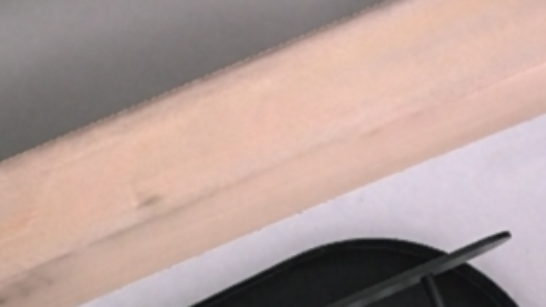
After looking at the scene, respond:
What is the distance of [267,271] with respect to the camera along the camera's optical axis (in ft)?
1.57

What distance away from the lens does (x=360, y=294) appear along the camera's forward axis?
0.32 meters

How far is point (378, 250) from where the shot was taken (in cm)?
50.7

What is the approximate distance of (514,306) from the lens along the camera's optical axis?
47.6 cm

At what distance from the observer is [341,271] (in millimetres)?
506

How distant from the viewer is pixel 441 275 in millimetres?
505

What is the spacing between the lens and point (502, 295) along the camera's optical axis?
481mm

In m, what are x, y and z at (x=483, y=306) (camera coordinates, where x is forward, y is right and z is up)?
(0.502, 0.090, -0.065)

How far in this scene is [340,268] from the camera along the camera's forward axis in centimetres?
50.7

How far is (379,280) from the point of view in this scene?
50.5cm
